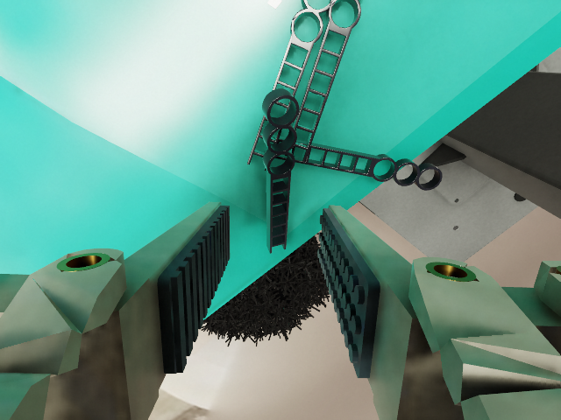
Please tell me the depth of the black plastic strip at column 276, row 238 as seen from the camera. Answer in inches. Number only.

5.1

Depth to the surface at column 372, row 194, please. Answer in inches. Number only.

24.6

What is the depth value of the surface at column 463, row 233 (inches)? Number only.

26.2

